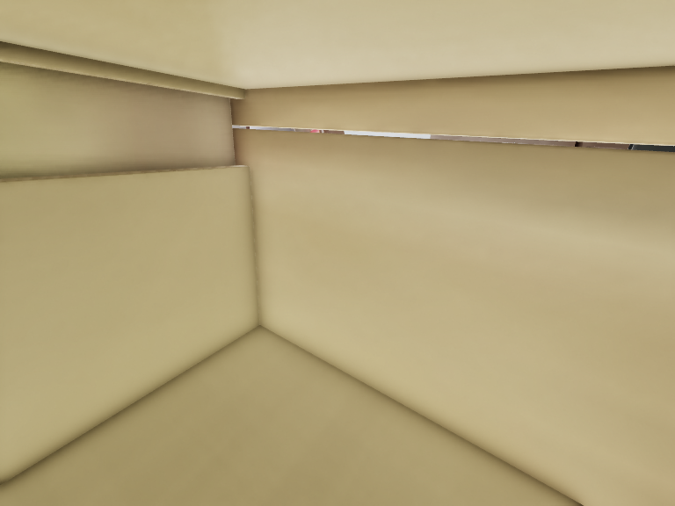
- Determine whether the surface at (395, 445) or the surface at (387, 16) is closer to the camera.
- The surface at (387, 16)
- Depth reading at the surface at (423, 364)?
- ~20.9 centimetres
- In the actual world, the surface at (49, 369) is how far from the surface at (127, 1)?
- ~20.4 centimetres
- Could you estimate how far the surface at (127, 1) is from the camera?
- ~7.8 centimetres
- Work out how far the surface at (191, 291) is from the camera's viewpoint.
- ~23.6 centimetres
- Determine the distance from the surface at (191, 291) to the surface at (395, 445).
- ~19.6 centimetres
